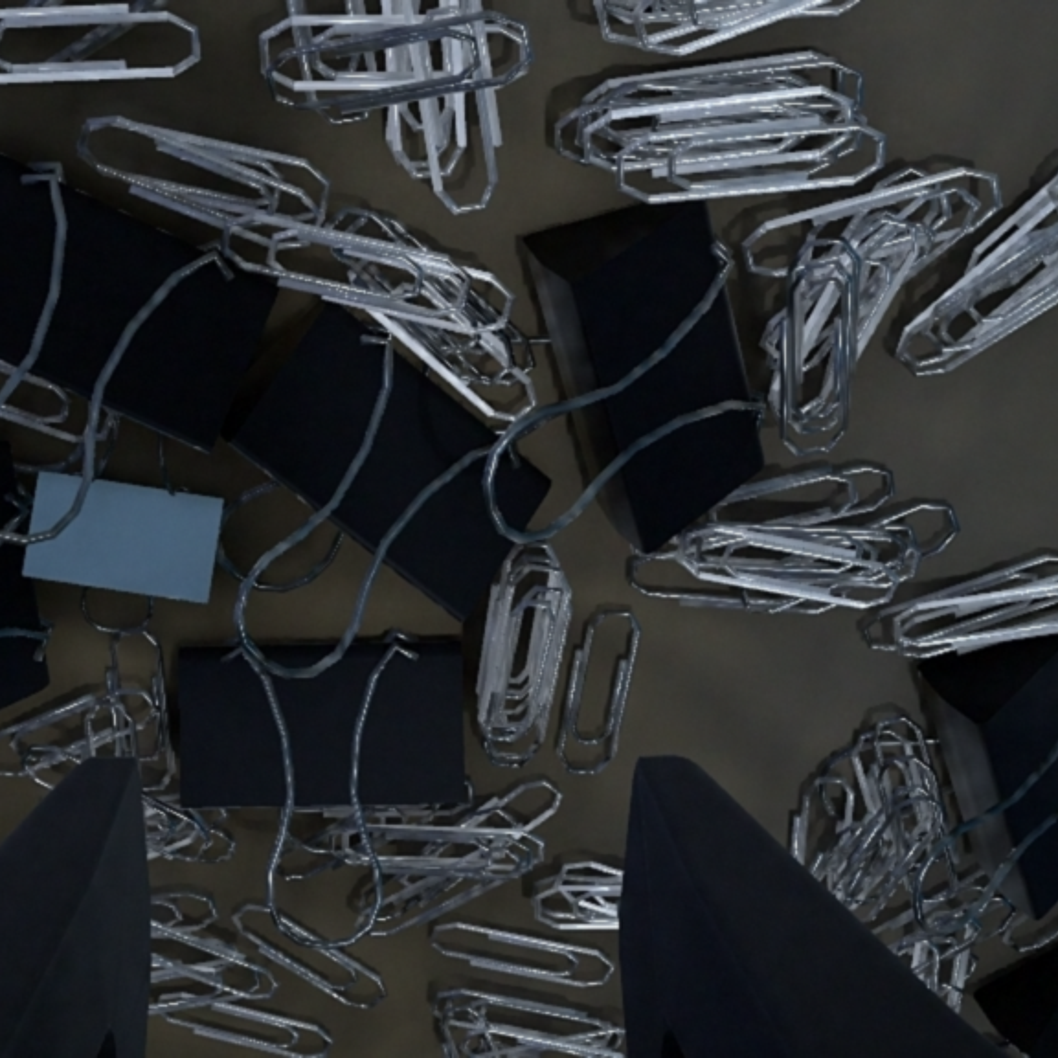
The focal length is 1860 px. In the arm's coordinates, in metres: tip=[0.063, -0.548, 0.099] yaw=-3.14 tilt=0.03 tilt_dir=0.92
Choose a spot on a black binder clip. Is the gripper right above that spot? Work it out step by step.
Black binder clip: pixel (57, 294)
Spot straight below the gripper: (391, 182)
Gap right in the picture ≈ -0.032 m
Gap up in the picture ≈ -0.008 m
Picture right, in the arm's axes = (cos(yaw), sin(yaw)) = (cos(-3.14), sin(-3.14)) = (-1.000, -0.002)
Picture up, in the arm's axes = (-sin(yaw), cos(yaw)) = (0.002, -1.000)
Move = gap right × picture right + gap up × picture up = -0.032 × (-1.000, -0.002) + (-0.008) × (0.002, -1.000) = (0.032, 0.008) m
Target = tip + move = (0.063, -0.548) + (0.032, 0.008) = (0.095, -0.540) m
Length of the move = √(0.032² + 0.008²) = 0.033 m
Lined up (within 0.02 m)? 0.033 ≥ 0.02, so no
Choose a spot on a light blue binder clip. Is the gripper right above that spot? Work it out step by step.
Light blue binder clip: pixel (135, 539)
Spot straight below the gripper: (391, 182)
Gap right in the picture ≈ -0.027 m
Gap up in the picture ≈ -0.039 m
Picture right, in the arm's axes = (cos(yaw), sin(yaw)) = (cos(-3.14), sin(-3.14)) = (-1.000, -0.002)
Picture up, in the arm's axes = (-sin(yaw), cos(yaw)) = (0.002, -1.000)
Move = gap right × picture right + gap up × picture up = -0.027 × (-1.000, -0.002) + (-0.039) × (0.002, -1.000) = (0.027, 0.039) m
Target = tip + move = (0.063, -0.548) + (0.027, 0.039) = (0.090, -0.509) m
Length of the move = √(0.027² + 0.039²) = 0.047 m
Lined up (within 0.02 m)? 0.047 ≥ 0.02, so no
